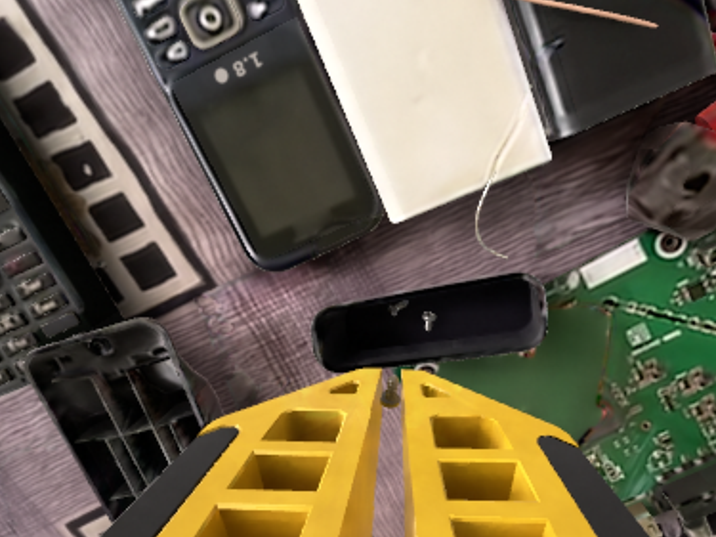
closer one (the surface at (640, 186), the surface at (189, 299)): The surface at (640, 186)
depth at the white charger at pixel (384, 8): 10.7cm
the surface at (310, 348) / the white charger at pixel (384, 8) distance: 11.7cm
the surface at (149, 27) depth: 12.9cm
